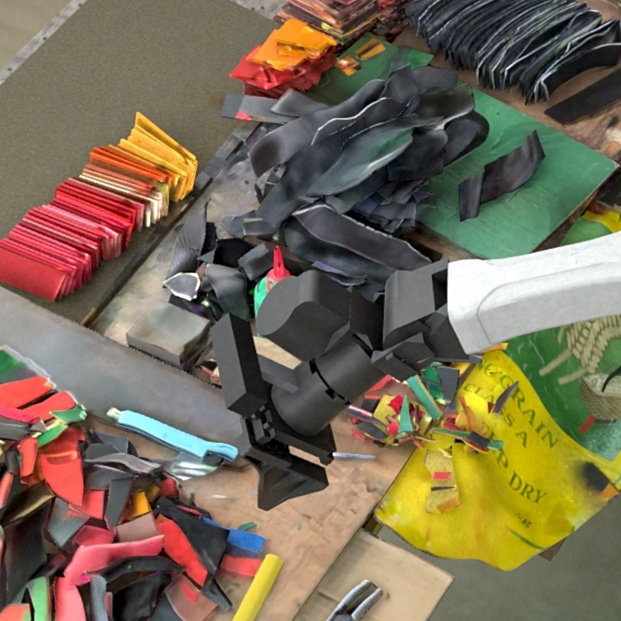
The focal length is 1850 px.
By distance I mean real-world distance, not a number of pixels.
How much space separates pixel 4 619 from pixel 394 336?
0.47m

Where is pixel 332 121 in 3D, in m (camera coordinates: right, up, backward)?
(0.024, 0.208, -2.038)

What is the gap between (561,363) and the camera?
6.554 ft

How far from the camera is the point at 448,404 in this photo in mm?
1852

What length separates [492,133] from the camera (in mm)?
2142

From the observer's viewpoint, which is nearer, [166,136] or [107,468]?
[107,468]

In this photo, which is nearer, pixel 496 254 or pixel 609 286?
pixel 609 286

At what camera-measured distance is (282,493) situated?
1669mm

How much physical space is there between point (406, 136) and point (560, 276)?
1.830ft

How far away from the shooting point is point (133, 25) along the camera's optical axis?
2322 mm

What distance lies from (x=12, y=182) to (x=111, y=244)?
17.2cm

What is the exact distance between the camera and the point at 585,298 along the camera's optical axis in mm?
1489

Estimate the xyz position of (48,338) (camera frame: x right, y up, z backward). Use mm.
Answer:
(-272, -29, -1917)

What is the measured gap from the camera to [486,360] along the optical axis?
6.313 feet

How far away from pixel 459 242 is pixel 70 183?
44.1 centimetres

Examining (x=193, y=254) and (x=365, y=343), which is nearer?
(x=365, y=343)

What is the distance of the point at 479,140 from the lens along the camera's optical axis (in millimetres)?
2099

